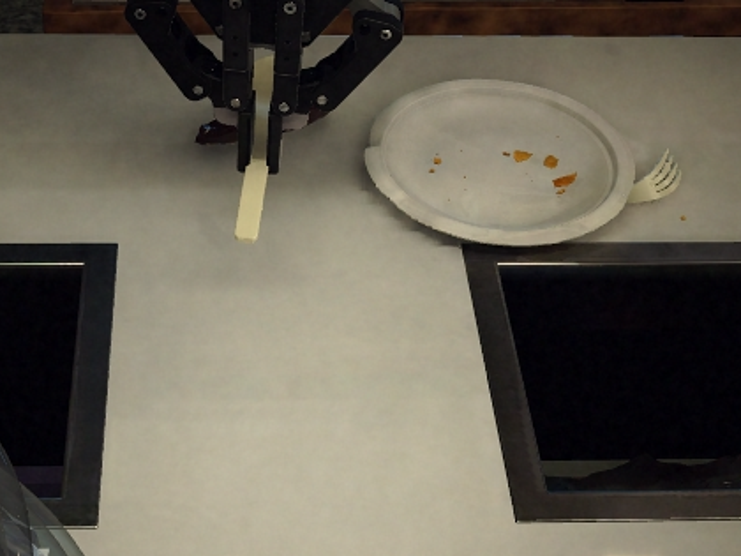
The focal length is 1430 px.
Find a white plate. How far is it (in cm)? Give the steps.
Location: (558, 189)
Edges: (365, 162), (633, 162)
Span in pixels = 633 − 365 = 268 px
Real span ≈ 15.0 cm
Depth = focal length × real span ÷ span in pixels = 1430 × 15.0 ÷ 268 = 80.0 cm
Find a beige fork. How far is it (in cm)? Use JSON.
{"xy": [643, 189], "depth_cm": 79.1}
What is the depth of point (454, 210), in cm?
77.9
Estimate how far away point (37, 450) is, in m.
1.109
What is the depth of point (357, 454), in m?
0.651
